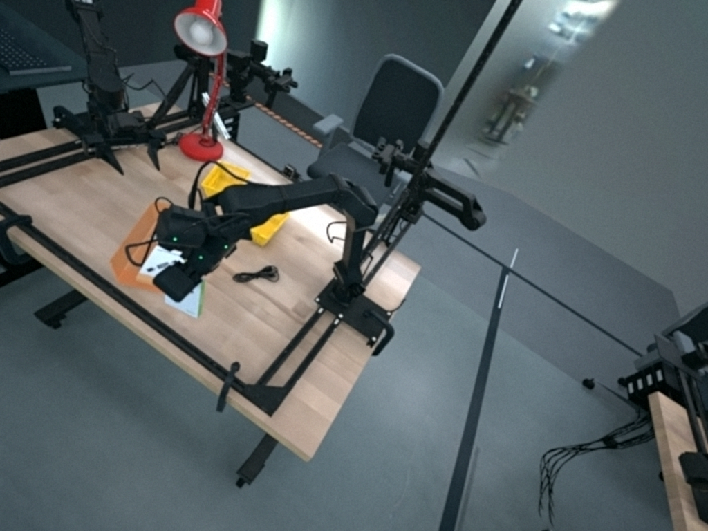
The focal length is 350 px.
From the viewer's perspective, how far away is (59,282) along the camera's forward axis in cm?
159.7

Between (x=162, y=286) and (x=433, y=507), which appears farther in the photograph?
(x=433, y=507)

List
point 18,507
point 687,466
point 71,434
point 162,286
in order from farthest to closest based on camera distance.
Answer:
1. point 71,434
2. point 18,507
3. point 687,466
4. point 162,286

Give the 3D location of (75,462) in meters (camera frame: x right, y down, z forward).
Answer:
(-0.969, 0.685, 1.222)

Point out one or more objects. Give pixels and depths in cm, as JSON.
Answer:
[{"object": "red desk lamp", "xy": [202, 21], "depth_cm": 93.2}, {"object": "black bundled cable", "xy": [267, 269], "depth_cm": 101.5}, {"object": "keyboard", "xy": [14, 48], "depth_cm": 116.6}]

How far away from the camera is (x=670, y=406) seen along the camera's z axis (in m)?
1.23

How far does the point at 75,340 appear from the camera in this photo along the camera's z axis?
1.47 metres

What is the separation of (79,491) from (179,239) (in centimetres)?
119.5

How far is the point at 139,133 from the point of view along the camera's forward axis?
118.4 cm

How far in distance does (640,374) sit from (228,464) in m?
1.70

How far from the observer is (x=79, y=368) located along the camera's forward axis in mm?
1408

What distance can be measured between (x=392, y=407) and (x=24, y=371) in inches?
60.82

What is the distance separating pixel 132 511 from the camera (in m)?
1.19

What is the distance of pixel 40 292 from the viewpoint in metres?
1.54

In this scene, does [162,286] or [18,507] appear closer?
[162,286]

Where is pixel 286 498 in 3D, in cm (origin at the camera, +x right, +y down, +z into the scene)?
(-26.3, 90.9, 136.7)

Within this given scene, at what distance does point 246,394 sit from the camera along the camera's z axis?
76.6 cm

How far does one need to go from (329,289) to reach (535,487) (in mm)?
1606
